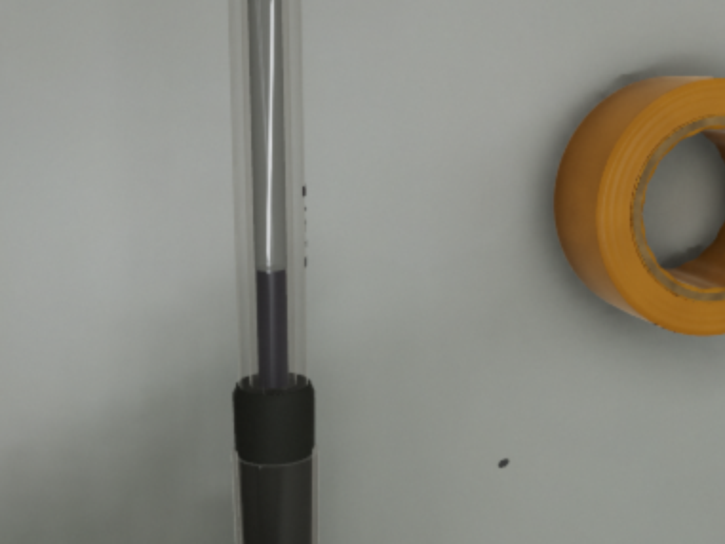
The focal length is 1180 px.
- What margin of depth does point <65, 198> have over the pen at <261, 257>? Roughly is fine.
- By about 4cm.
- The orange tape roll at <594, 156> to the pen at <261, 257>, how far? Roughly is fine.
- 7cm
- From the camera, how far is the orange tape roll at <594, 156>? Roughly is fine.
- It's about 18cm away.
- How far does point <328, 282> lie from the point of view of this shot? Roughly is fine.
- 19cm.
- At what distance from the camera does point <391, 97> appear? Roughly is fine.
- I'd estimate 19cm.
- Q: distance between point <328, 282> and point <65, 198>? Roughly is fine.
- approx 4cm
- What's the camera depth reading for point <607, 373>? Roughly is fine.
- The depth is 21cm.
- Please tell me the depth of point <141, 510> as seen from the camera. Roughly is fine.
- Roughly 19cm.
